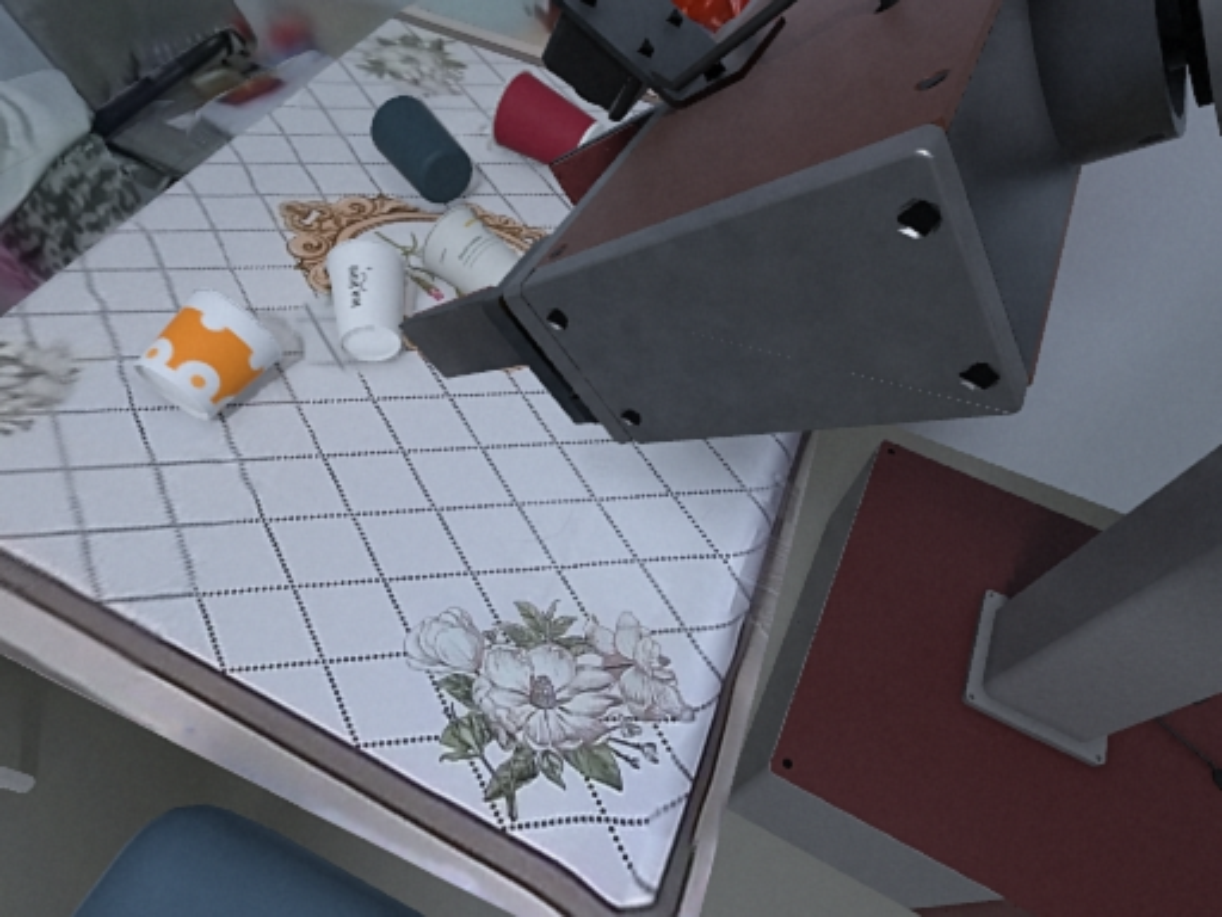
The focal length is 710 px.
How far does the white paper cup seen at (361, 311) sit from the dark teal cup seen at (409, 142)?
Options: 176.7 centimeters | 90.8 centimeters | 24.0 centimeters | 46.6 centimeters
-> 24.0 centimeters
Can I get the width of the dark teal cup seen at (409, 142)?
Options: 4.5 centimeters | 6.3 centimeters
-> 6.3 centimeters
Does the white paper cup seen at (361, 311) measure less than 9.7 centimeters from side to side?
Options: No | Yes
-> Yes
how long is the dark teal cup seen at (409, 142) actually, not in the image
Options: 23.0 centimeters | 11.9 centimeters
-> 11.9 centimeters
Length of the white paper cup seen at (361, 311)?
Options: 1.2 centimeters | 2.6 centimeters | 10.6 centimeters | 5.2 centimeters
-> 10.6 centimeters
